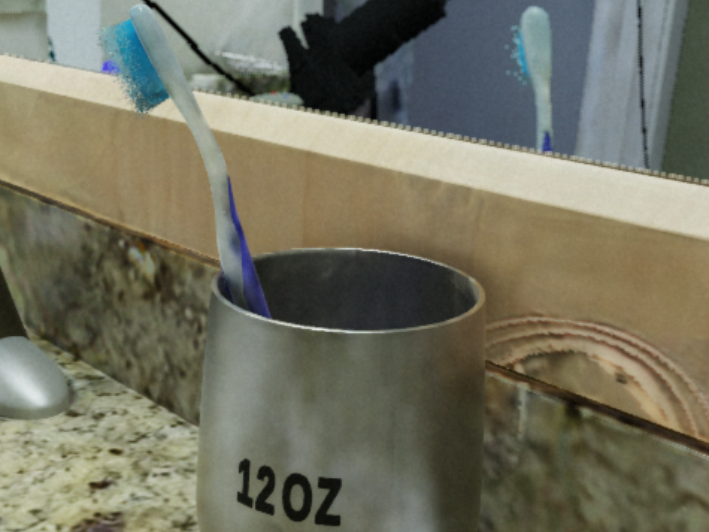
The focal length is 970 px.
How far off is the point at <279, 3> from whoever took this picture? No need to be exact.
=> roughly 37 centimeters
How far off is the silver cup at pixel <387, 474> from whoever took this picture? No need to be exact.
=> roughly 25 centimeters
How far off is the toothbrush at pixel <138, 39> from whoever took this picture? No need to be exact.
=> roughly 27 centimeters
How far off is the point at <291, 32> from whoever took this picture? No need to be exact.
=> roughly 37 centimeters
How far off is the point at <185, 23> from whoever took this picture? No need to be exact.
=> roughly 41 centimeters
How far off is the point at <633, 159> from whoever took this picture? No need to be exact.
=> roughly 28 centimeters
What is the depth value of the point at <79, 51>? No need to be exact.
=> roughly 47 centimeters
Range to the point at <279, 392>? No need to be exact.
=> roughly 25 centimeters
